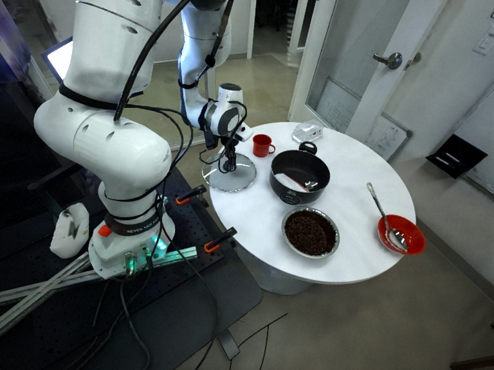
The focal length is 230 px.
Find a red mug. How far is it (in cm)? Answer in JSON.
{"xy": [262, 150], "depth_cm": 108.9}
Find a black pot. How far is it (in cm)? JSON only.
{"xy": [297, 169], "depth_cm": 108.4}
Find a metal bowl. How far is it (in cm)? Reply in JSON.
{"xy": [331, 230], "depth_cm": 81.5}
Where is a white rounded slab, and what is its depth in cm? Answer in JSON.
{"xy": [71, 236], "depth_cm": 58.8}
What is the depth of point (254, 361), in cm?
118.9
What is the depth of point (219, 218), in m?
0.886
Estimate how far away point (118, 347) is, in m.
0.530
